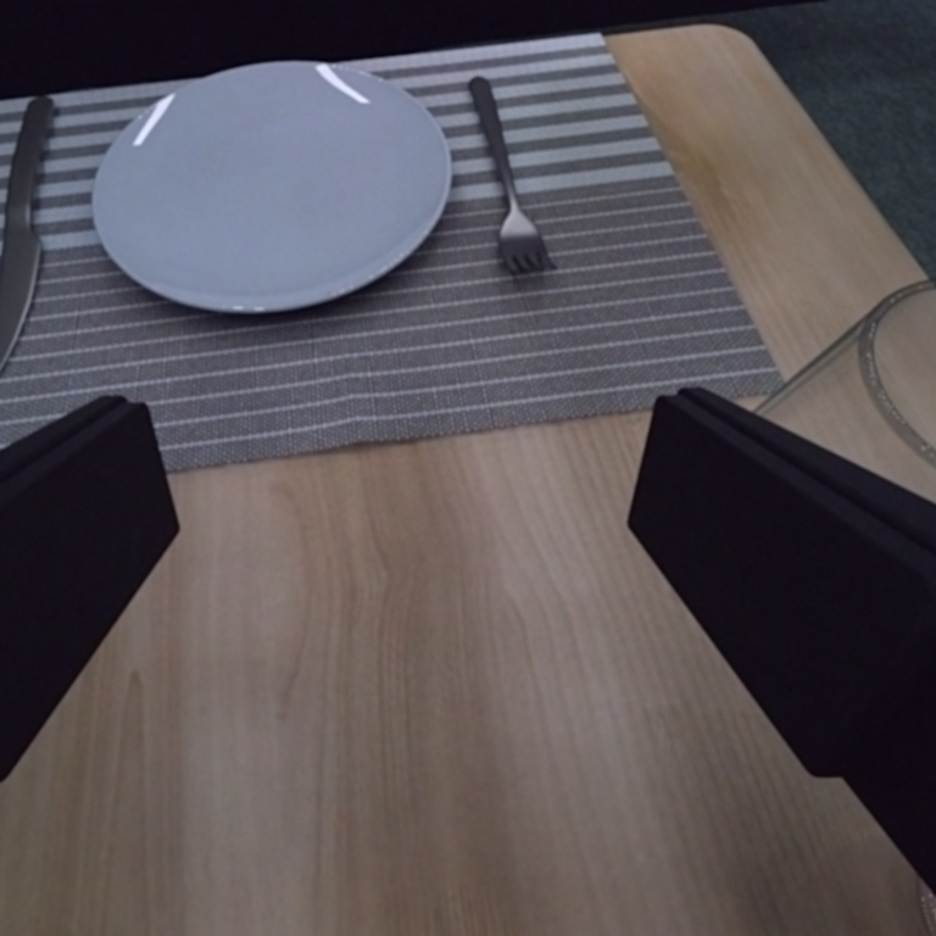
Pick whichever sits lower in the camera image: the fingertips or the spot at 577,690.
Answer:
In the camera image, the spot at 577,690 appears lower than the fingertips.
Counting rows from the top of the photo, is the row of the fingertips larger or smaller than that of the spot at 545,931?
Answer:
The row number is smaller for the fingertips.
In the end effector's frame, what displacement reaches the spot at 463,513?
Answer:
The hand-frame displacement from the fingertips to the spot at 463,513 is 2.8 centimetres to the right, 8.4 centimetres down and 11.8 centimetres forward.
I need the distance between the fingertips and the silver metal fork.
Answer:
Distance is 24.4 centimetres.
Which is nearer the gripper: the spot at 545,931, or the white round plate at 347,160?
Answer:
Pretty sure it's the spot at 545,931.
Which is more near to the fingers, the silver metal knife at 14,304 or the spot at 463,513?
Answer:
The spot at 463,513, it's closer.
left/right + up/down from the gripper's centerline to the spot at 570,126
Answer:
Go 11.0 centimetres to the right and 8.6 centimetres up.
